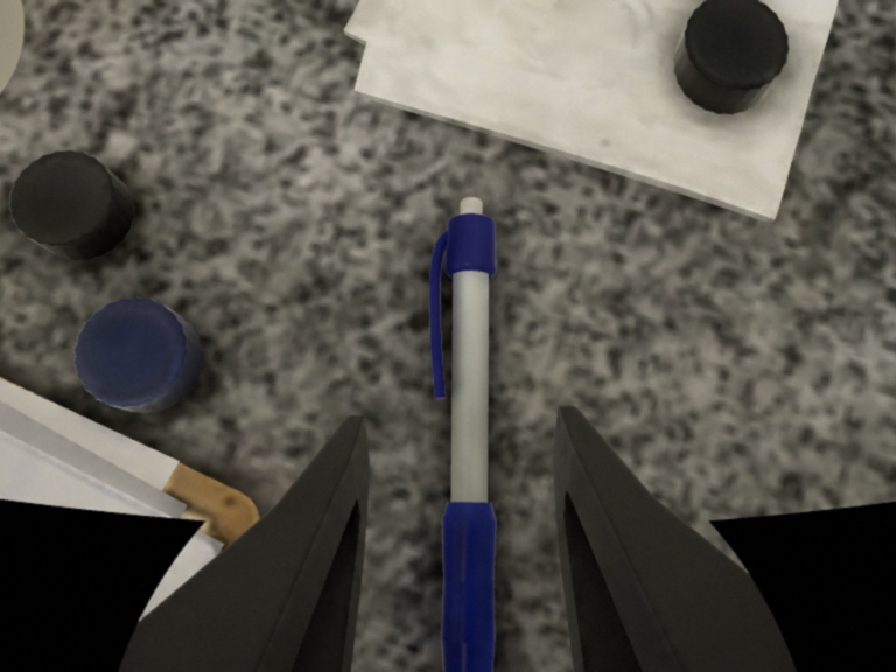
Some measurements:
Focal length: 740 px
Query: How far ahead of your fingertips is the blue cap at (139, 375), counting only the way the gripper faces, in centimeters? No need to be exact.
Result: Around 3 centimeters forward.
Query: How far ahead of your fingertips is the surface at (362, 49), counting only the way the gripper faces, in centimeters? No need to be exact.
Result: Around 11 centimeters forward.
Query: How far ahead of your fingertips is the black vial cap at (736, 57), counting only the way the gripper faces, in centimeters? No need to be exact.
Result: Around 9 centimeters forward.
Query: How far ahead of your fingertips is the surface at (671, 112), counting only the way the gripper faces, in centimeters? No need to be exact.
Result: Around 10 centimeters forward.
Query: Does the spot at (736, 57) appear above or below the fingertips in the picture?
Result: In the picture, the spot at (736, 57) is above the fingertips.
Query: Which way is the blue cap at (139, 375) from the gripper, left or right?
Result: Left.
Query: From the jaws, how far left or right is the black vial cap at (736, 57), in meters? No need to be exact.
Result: For the black vial cap at (736, 57): 0.07 meters to the right.
